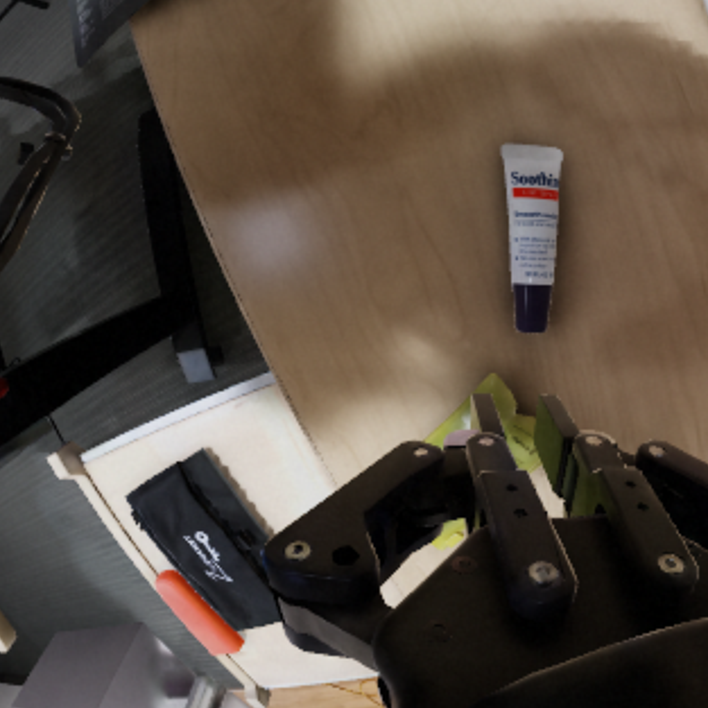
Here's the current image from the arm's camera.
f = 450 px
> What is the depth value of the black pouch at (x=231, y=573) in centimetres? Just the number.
35.1
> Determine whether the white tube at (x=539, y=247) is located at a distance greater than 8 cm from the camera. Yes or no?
yes
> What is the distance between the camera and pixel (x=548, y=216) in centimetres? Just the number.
17.5
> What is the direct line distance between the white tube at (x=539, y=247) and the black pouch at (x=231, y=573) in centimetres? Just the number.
34.4
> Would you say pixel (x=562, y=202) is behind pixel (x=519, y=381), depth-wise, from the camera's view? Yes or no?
no
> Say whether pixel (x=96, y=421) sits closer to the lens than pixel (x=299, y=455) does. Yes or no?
no
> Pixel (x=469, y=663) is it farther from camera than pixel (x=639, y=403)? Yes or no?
no
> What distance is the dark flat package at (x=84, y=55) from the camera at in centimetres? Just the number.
20.2
